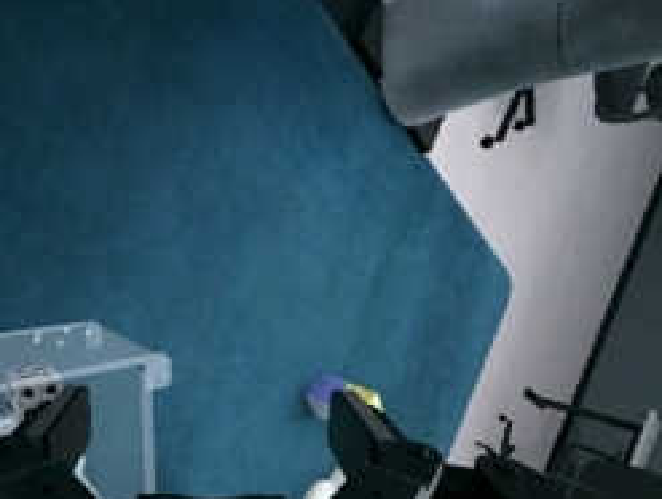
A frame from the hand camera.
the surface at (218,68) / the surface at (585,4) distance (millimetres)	265
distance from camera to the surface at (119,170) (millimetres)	275
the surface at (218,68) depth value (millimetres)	339
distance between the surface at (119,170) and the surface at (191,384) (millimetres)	185
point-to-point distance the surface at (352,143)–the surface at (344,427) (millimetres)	383
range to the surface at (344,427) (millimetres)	127
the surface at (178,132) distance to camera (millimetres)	312
